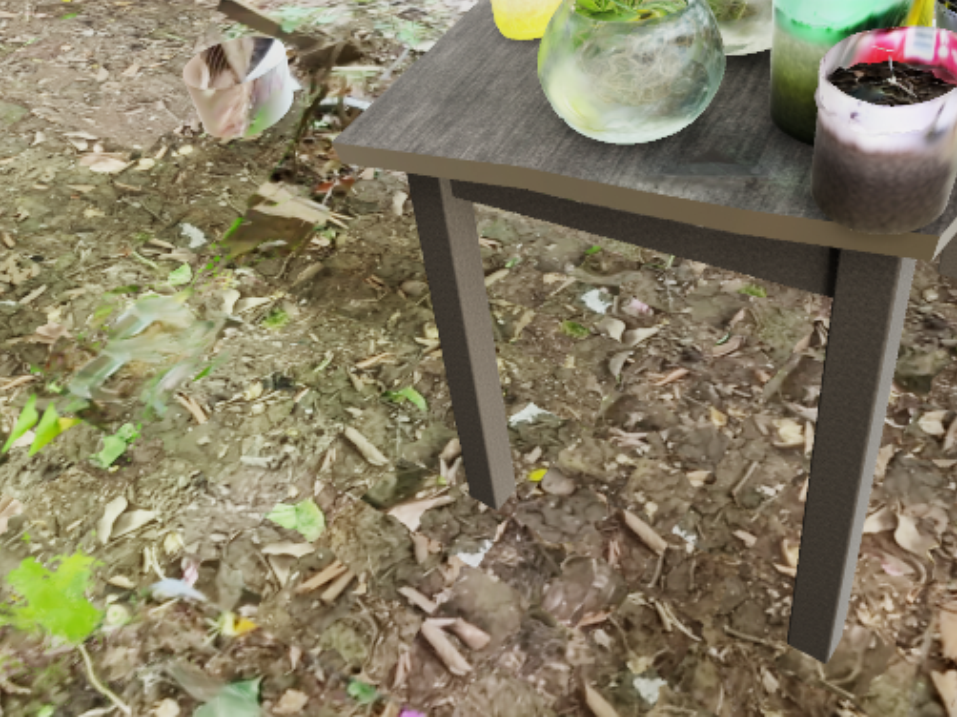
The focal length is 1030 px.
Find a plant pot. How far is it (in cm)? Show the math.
Pixel: (881, 113)
Endpoints: (877, 234), (902, 27)
Size in the image = sqrt((902 - 877)**2 + (234 - 27)**2) = 209 px
True size ~ 15.8 cm
Depth = focal length * true size / size in the image = 1030 * 15.8 / 209 = 77.9 cm
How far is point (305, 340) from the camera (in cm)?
184.2
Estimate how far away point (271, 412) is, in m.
1.709
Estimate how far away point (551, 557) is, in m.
1.413
